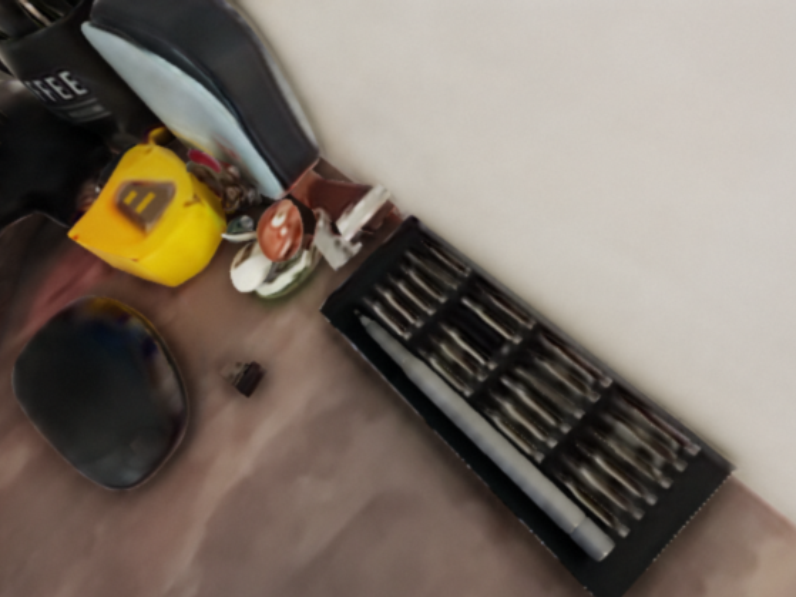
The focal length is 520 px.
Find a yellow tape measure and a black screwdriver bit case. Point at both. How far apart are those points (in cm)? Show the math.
Yellow tape measure: pixel (121, 227), depth ≈ 26.3 cm
Black screwdriver bit case: pixel (655, 466), depth ≈ 17.7 cm
Offset across the image ≈ 24.8 cm
Depth offset = 26.3 - 17.7 = 8.6 cm
Total distance = √(offset across the image² + depth offset²) = √(24.8² + 8.6²) = 26.2 cm
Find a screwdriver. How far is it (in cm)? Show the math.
Position in the image: (499, 452)
Edge pixels: (358, 310), (606, 554)
Apparent size = √((606 - 358)² + (554 - 310)²) = 348 px
Real size ≈ 13.2 cm
Distance from the camera = focal length × real size / apparent size = 520 × 13.2 / 348 = 19.7 cm
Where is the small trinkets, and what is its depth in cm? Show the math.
Position in the image: (279, 252)
Edge pixels: (232, 278), (379, 183)
Apparent size = √((379 - 232)² + (278 - 183)²) = 175 px
Real size ≈ 8.3 cm
Distance from the camera = focal length × real size / apparent size = 520 × 8.3 / 175 = 24.7 cm
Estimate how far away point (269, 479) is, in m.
0.226
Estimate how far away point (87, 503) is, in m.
0.243
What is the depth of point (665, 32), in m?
0.080
